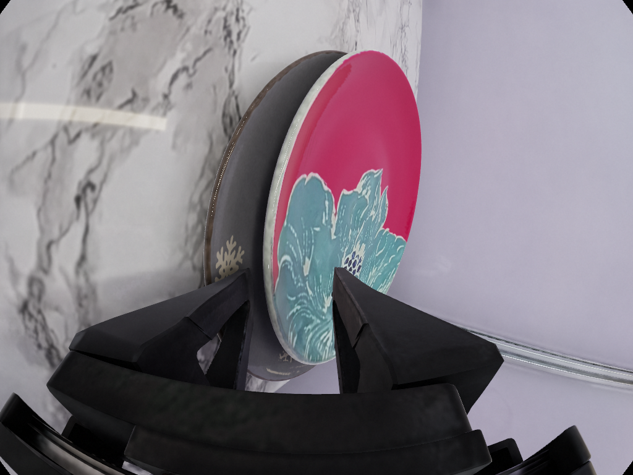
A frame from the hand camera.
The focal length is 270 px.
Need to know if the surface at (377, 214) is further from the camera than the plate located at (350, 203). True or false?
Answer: True
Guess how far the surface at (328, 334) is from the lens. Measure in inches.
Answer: ~7.2 in
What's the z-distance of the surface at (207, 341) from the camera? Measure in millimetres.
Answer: ~62 mm
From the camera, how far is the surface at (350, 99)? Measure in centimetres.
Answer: ~13.4 cm
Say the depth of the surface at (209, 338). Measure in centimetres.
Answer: ~6.2 cm
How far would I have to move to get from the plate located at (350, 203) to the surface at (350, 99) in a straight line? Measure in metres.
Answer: ~0.068 m
